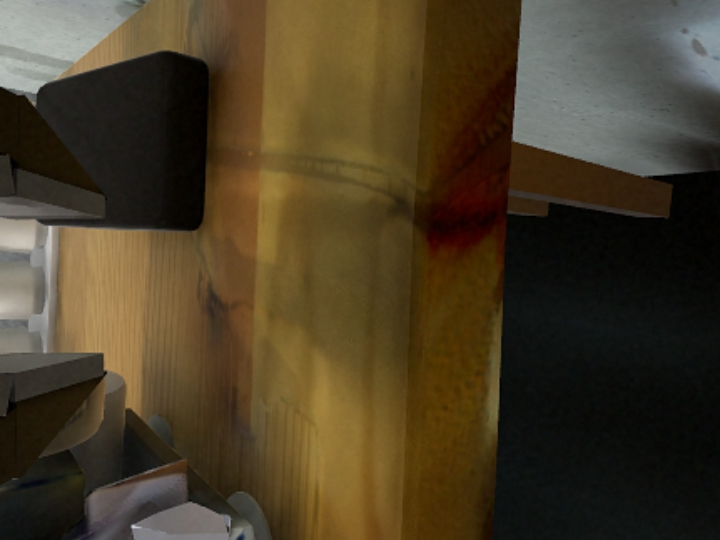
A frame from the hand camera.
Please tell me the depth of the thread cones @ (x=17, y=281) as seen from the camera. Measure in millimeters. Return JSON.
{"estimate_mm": 478}

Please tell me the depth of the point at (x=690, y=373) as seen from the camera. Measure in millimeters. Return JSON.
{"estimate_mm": 832}

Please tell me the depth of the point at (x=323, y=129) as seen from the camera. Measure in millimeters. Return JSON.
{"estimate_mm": 195}

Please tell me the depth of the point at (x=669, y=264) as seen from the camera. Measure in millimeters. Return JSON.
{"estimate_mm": 858}

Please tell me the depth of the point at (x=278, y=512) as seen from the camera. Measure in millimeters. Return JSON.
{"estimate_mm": 213}

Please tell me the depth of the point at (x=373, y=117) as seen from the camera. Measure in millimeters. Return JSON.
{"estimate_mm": 174}

